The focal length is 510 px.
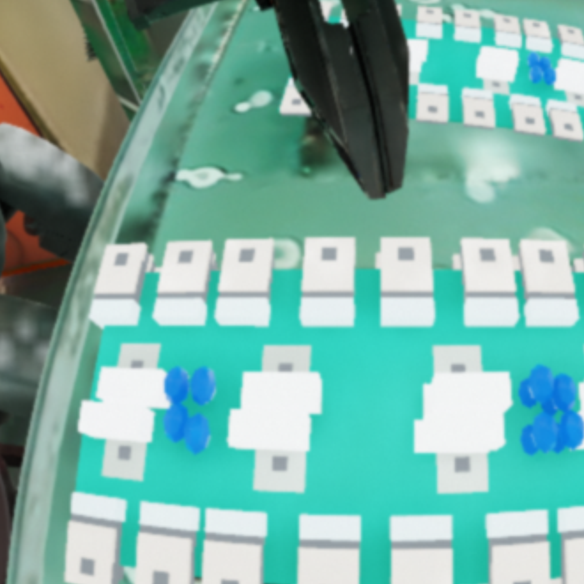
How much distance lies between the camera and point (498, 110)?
0.726ft

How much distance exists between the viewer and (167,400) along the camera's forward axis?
0.444 ft

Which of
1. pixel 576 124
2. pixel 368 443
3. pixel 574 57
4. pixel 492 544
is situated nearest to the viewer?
pixel 492 544

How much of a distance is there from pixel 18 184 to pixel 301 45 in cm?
44.2

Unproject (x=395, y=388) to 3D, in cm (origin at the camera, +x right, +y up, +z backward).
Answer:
(2.7, -2.6, -13.0)

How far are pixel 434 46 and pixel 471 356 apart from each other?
0.197 m

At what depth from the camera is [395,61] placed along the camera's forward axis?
0.135 meters

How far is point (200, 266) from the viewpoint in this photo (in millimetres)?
149

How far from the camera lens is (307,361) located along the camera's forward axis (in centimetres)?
13.7

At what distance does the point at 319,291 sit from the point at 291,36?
73 millimetres

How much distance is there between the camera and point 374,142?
0.139 m

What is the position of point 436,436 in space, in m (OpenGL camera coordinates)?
(0.034, -0.035, -0.114)

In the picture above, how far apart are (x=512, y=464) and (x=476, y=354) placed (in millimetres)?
32

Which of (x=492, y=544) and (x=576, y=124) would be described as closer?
(x=492, y=544)

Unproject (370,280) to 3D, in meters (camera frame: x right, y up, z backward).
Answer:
(0.023, 0.003, -0.146)

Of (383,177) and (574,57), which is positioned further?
(574,57)

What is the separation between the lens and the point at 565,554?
98 mm

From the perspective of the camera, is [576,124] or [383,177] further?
[576,124]

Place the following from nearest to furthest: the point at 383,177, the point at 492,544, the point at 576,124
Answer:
the point at 492,544, the point at 383,177, the point at 576,124

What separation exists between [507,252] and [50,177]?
1.626 feet

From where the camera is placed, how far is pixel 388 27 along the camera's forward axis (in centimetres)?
13.3

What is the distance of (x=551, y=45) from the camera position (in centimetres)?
23.6

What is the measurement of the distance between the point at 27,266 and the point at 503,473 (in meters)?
1.233
